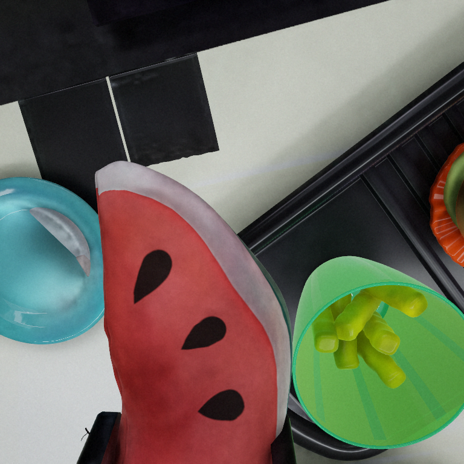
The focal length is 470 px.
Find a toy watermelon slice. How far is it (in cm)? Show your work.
Position in the image: (201, 378)
Edges: (103, 317), (286, 306)
Size in the image = √((286 - 103)² + (317 - 306)²) = 183 px
Actual size ≈ 5.2 cm
Depth = focal length × actual size / size in the image = 470 × 5.2 / 183 = 13.4 cm
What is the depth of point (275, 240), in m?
0.269
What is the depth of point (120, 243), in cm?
12.4
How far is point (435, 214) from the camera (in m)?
0.240
